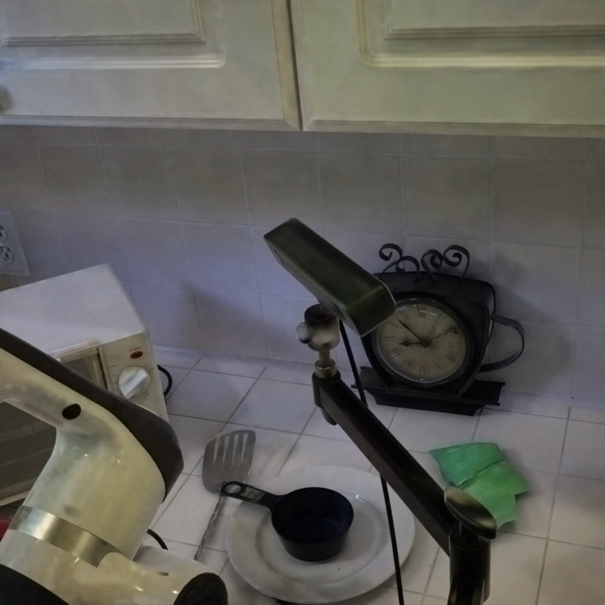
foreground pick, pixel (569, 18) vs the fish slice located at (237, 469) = pixel (569, 18)
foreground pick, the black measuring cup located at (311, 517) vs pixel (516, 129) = pixel (516, 129)
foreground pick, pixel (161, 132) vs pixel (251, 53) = pixel (251, 53)
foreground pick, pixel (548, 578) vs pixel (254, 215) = pixel (548, 578)
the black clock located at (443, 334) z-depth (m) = 1.093
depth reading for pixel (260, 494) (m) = 0.989
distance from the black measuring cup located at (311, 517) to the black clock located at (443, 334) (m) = 0.286
